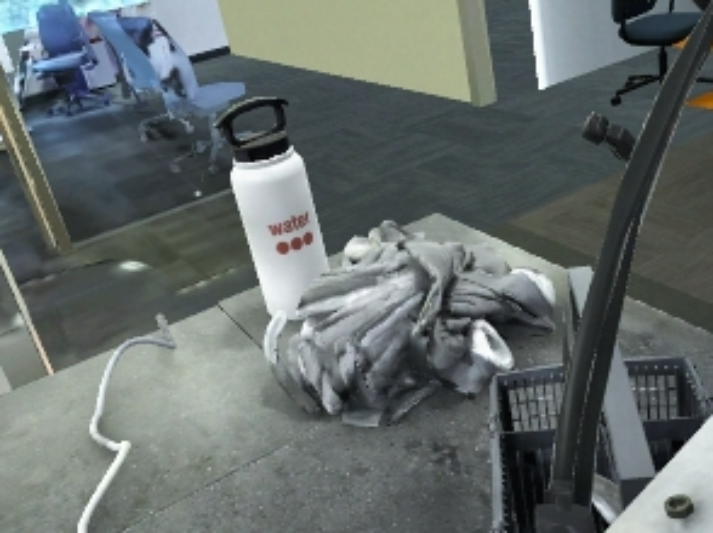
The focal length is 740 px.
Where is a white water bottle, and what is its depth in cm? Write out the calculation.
Pixel: (292, 262)
Edge pixels: (249, 243), (319, 225)
Span in the image = √((319 − 249)² + (243 − 225)²) = 72 px
Real span ≈ 8.9 cm
Depth = focal length × real span ÷ span in the image = 740 × 8.9 ÷ 72 = 91.5 cm
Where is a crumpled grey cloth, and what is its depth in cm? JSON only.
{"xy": [379, 316], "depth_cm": 76.1}
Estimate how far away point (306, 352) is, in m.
0.79
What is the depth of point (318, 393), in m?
0.76
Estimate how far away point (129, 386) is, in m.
0.89
